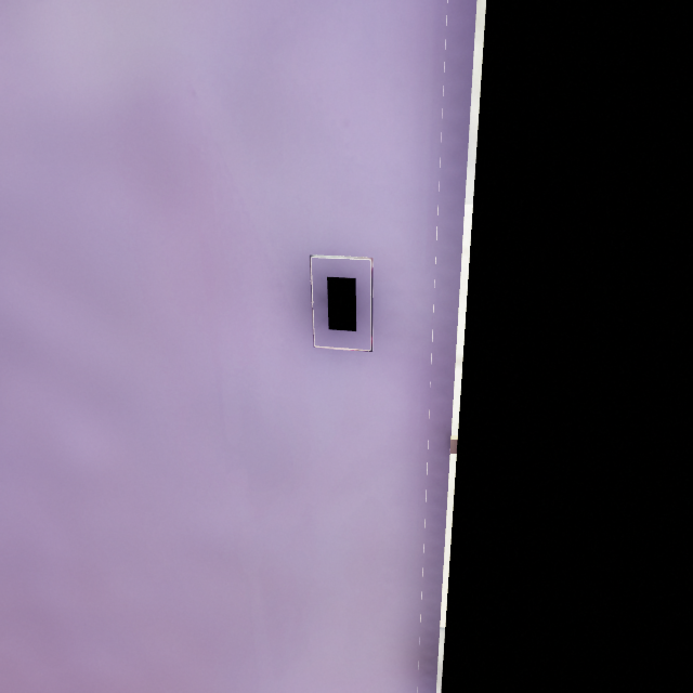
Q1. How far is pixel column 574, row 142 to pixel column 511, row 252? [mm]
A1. 120 millimeters.

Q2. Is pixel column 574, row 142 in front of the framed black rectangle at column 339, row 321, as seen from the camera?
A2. Yes.

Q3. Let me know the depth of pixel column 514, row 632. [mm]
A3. 817 millimeters.

